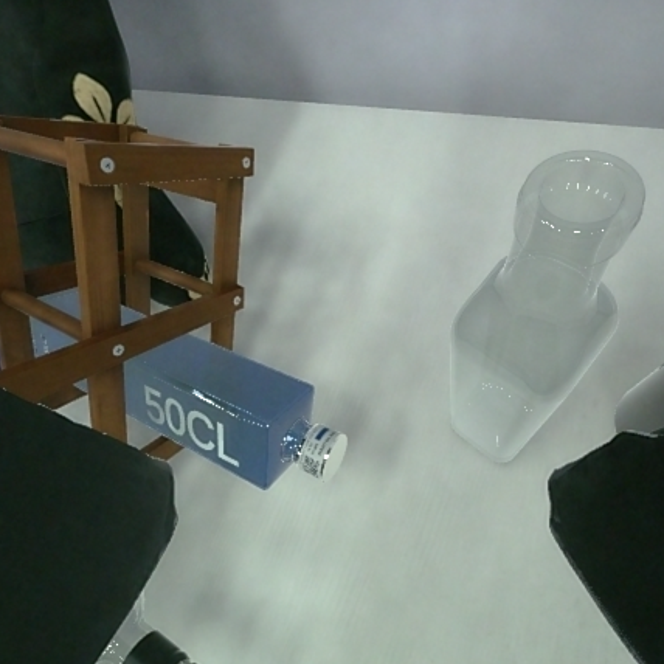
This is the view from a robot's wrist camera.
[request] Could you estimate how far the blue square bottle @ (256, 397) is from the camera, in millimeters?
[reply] 280
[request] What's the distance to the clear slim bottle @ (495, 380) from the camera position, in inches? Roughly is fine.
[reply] 7
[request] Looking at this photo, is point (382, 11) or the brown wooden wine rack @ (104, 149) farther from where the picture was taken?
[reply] point (382, 11)
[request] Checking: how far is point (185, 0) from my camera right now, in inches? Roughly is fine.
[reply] 21
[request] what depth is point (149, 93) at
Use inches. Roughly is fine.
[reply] 26
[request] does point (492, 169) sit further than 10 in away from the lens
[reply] yes
